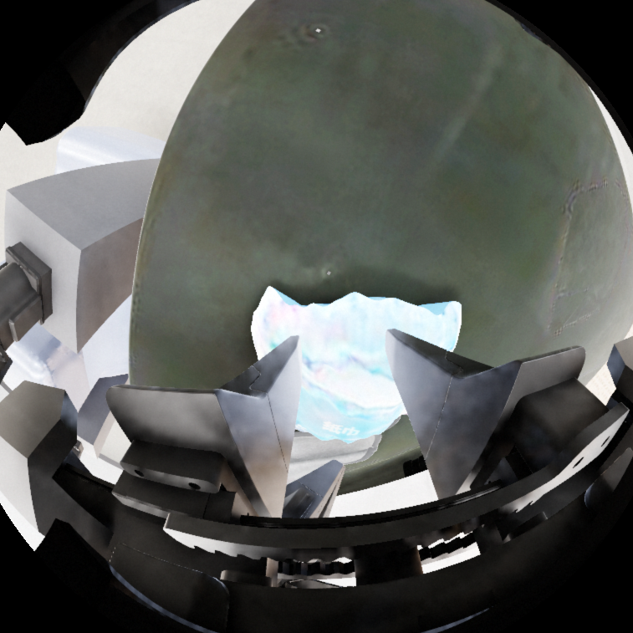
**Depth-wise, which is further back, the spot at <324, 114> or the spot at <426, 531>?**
The spot at <324, 114>

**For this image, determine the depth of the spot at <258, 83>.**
8.6 cm

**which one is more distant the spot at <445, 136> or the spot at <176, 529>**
The spot at <445, 136>

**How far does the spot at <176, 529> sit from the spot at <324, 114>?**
15.5 cm

